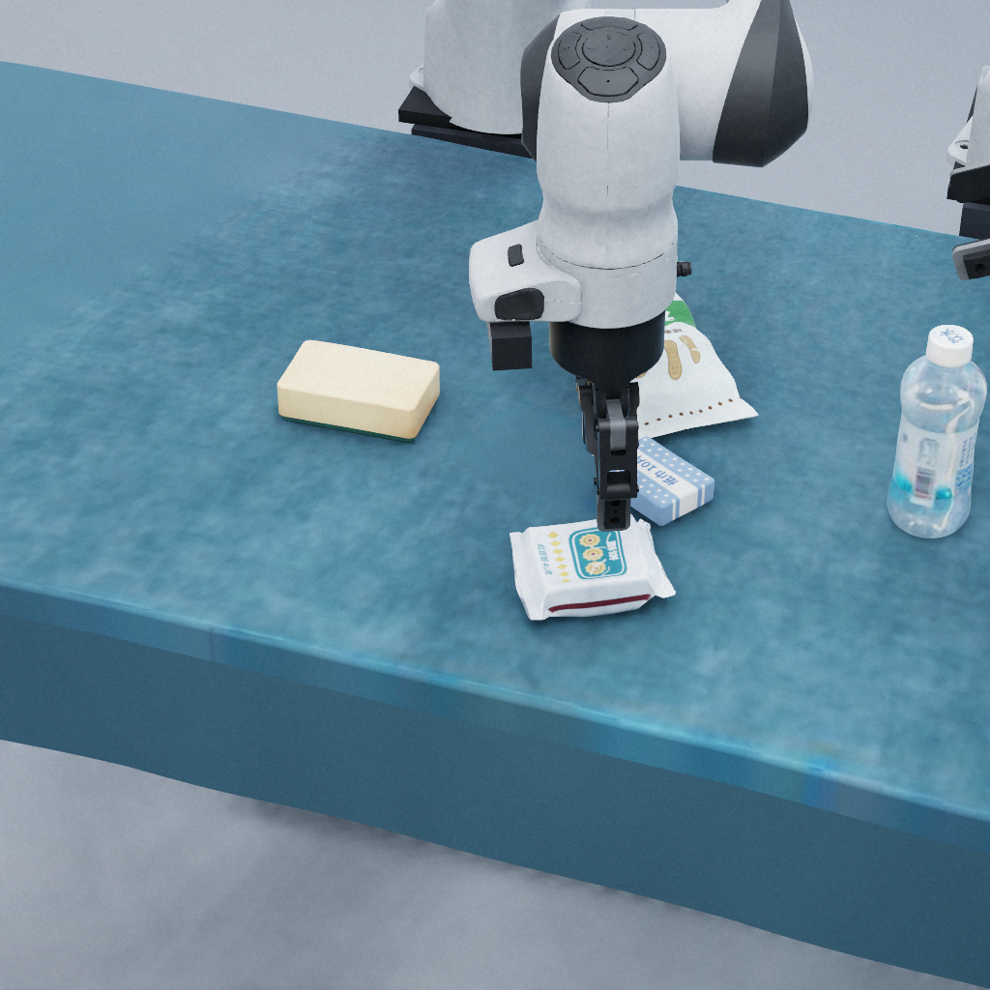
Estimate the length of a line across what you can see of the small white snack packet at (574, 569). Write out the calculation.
Physical span ≈ 10.0 cm
Edges: (515, 577), (658, 559)
Apparent span = √((658 - 515)² + (577 - 559)²) = 144 px
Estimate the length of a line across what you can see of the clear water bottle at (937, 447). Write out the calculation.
Physical span ≈ 5.4 cm
Edges: (897, 443), (973, 452)
Apparent span = √((973 - 897)² + (452 - 443)²) = 77 px
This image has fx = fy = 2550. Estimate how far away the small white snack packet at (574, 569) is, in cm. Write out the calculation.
Distance from the camera = focal length × physical span / apparent span = 2550 × 10.0 / 144 = 177.1 cm
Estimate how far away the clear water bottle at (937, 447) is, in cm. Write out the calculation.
Distance from the camera = focal length × physical span / apparent span = 2550 × 5.4 / 77 = 178.8 cm
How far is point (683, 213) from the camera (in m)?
2.195
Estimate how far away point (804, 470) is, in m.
1.901
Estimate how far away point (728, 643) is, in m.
1.745
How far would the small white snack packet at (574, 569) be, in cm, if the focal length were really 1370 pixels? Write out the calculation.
Distance from the camera = focal length × physical span / apparent span = 1370 × 10.0 / 144 = 95.1 cm
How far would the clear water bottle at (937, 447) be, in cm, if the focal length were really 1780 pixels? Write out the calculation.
Distance from the camera = focal length × physical span / apparent span = 1780 × 5.4 / 77 = 124.8 cm
